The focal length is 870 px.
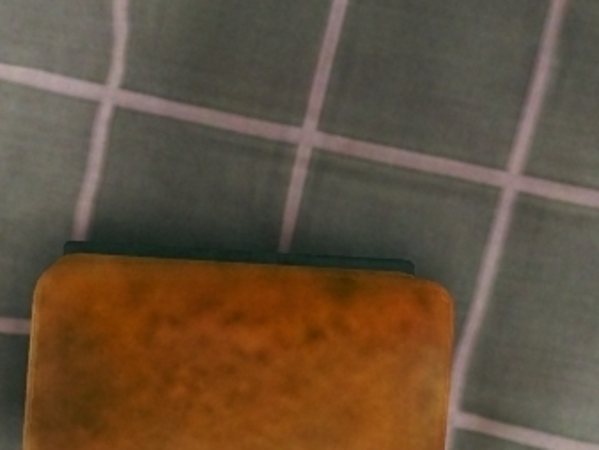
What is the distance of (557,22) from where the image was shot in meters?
0.164

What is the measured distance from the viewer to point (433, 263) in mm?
169

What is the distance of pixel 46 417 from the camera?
0.132 meters

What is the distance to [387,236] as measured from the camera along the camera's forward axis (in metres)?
0.167

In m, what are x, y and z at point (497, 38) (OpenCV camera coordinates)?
(0.035, -0.034, 0.163)

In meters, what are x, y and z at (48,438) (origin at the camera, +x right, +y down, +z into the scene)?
(-0.039, 0.033, 0.132)

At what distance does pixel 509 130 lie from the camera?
0.546 ft

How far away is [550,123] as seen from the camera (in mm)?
167

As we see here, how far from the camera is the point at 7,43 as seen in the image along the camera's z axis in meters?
0.157

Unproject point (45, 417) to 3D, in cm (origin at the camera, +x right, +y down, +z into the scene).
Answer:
(-4.0, 3.0, 13.2)

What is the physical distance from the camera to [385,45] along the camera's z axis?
162 millimetres

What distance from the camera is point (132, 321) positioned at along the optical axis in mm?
135
